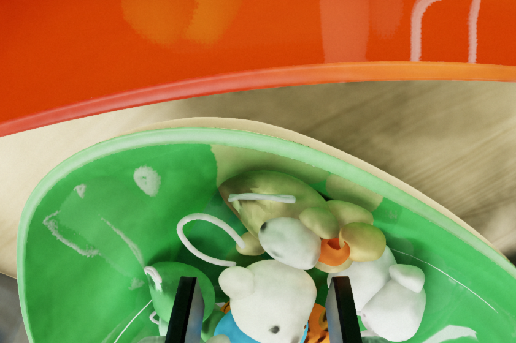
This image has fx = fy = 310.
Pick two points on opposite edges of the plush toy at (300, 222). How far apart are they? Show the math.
Actual span ≈ 3.3 cm
Endpoints: (289, 265), (310, 186)
Span in the image = √((310 - 289)² + (265 - 186)²) = 82 px
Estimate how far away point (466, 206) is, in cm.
14.7
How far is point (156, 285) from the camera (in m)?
0.141
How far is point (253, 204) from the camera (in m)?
0.123
